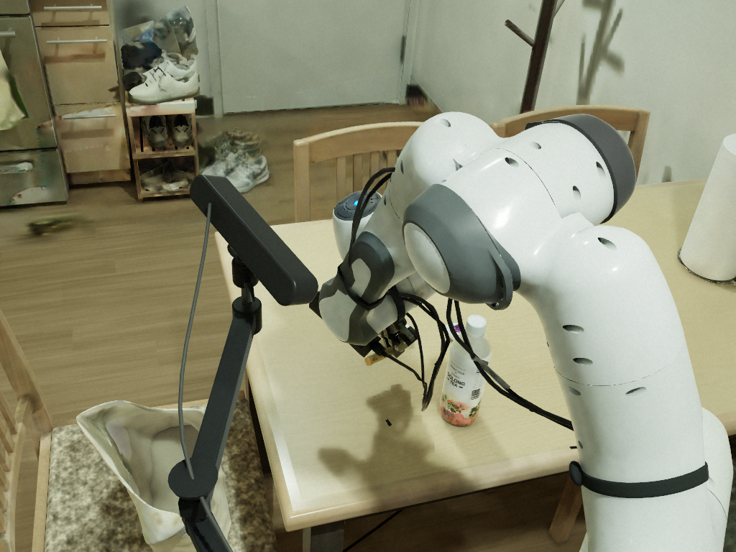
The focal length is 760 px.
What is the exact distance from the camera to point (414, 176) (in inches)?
28.52

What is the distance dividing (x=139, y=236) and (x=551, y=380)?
2.008m

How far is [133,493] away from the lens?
48.31 inches

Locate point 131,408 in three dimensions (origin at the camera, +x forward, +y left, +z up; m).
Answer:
(1.434, 0.448, -0.251)

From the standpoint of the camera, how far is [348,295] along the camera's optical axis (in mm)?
922

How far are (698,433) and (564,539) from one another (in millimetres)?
1459

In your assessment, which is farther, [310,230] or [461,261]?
[310,230]

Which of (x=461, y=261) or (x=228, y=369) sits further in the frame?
(x=228, y=369)

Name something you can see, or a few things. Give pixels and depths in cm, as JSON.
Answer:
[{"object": "chair", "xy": [351, 139], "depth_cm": 185.9}, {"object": "white trainer", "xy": [157, 88], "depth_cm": 284.8}]

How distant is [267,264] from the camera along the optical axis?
0.686 m

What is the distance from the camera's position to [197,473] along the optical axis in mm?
581

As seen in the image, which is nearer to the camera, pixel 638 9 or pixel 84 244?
pixel 638 9

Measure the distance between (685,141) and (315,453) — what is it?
4.815 feet

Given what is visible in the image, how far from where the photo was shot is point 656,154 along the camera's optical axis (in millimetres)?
2219

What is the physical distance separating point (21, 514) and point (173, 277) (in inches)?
40.31

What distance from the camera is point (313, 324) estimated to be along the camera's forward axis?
4.728 feet

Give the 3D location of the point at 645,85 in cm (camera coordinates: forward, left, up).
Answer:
(222.4, -81.2, 55.7)

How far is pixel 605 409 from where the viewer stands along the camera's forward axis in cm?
62.0
